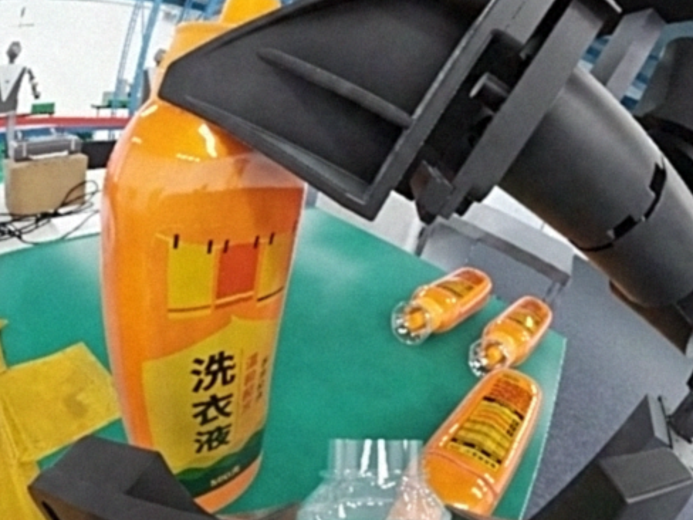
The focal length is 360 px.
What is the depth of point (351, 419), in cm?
36.5
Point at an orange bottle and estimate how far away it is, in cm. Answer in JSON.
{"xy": [446, 294], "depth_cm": 55.0}
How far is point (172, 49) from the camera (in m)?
0.08
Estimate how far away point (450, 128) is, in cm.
10.3
